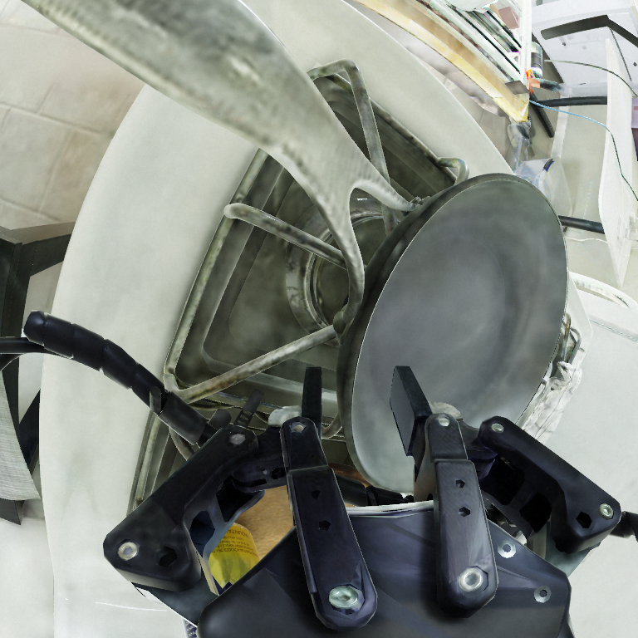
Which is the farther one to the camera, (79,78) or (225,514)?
(79,78)

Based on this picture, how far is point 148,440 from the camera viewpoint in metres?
0.17

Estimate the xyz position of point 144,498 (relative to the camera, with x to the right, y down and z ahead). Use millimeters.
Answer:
(-134, 138, 186)

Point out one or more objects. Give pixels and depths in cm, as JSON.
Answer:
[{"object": "grate", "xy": [285, 230], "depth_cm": 13.5}]

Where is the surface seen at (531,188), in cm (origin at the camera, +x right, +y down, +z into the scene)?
(11.7, -7.2, 13.4)

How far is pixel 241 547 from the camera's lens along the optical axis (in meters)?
0.14

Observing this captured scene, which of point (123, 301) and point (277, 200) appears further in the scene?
point (277, 200)

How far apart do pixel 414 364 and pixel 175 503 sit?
0.537 feet

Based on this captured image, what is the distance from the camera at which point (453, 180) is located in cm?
20.4

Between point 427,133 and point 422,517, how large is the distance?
0.751 ft

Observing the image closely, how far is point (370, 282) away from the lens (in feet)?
0.38

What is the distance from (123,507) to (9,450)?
0.946ft

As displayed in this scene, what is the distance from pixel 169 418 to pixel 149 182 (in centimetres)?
11.1

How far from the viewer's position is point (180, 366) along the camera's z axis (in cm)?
17.1

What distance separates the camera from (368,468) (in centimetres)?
15.2

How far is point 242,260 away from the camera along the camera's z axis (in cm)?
18.4

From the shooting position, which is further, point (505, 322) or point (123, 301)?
point (505, 322)

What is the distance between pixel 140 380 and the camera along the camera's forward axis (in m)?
0.10
